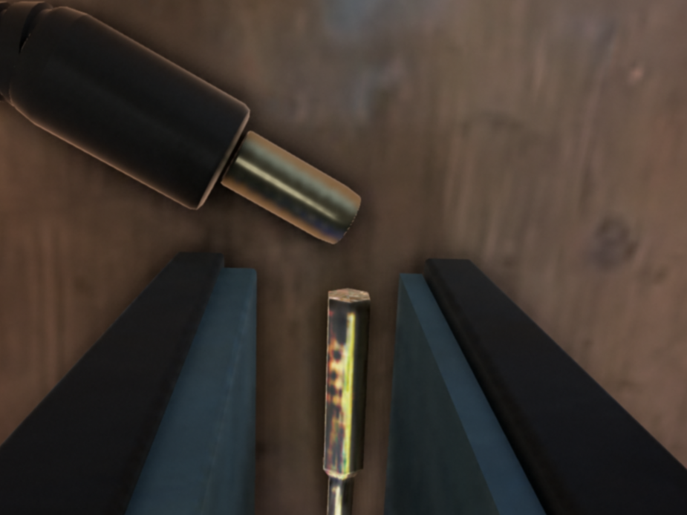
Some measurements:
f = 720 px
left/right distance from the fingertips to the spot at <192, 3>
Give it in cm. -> left: 1.1 cm
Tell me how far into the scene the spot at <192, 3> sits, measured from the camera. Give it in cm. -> around 6.3 cm
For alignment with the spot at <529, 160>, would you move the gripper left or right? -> right
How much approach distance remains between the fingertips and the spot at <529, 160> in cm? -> around 0.5 cm
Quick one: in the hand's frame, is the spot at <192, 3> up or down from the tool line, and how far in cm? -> up: 3.7 cm
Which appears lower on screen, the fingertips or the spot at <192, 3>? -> the fingertips
